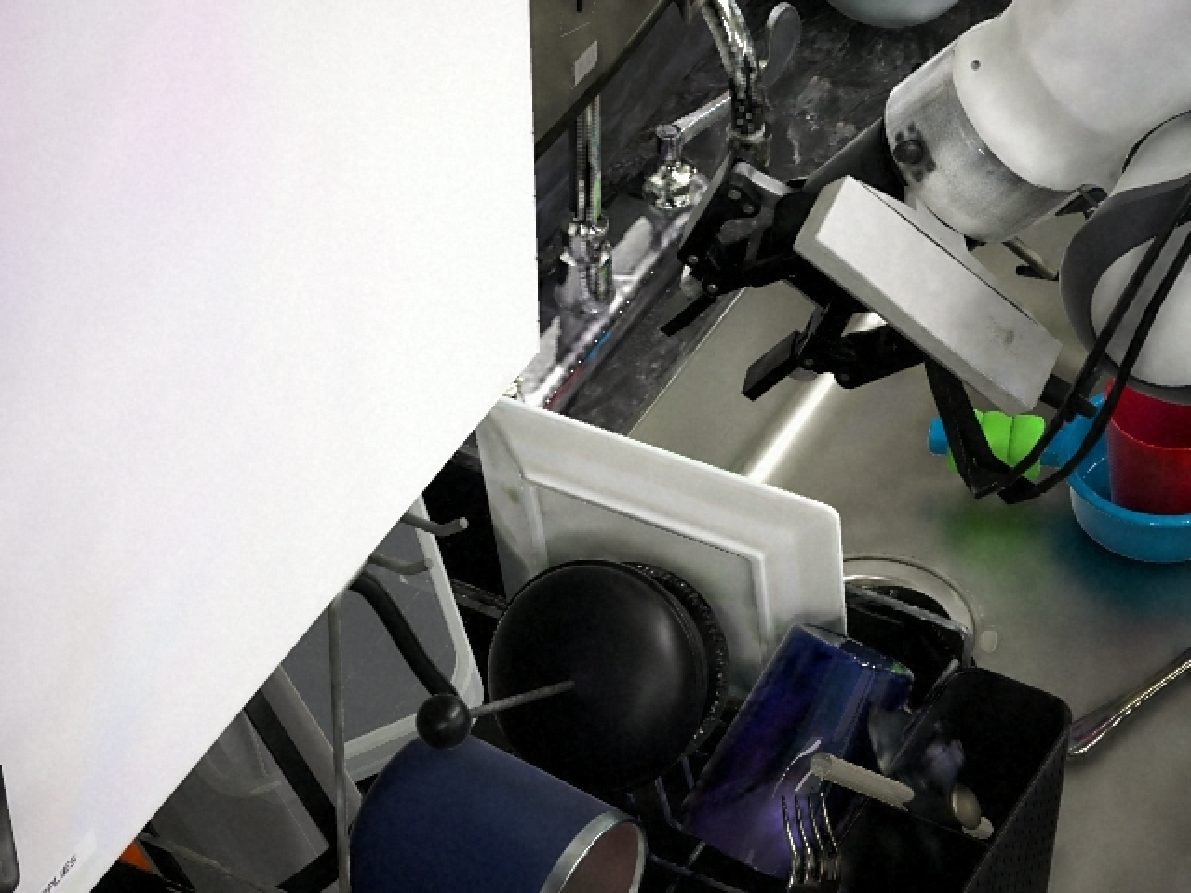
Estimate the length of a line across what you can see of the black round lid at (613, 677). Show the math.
Physical size ~ 11.2 cm
Edge pixels: (491, 641), (723, 710)
Size in pixels = sqrt((723 - 491)**2 + (710 - 641)**2) = 242 px
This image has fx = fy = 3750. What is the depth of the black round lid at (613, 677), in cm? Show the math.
Distance = focal length * physical size / size in pixels = 3750 * 11.2 / 242 = 173.6 cm
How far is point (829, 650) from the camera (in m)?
1.636
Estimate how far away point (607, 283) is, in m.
2.058
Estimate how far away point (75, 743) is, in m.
1.144
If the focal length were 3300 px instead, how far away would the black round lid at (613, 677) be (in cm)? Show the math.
Distance = focal length * physical size / size in pixels = 3300 * 11.2 / 242 = 152.7 cm
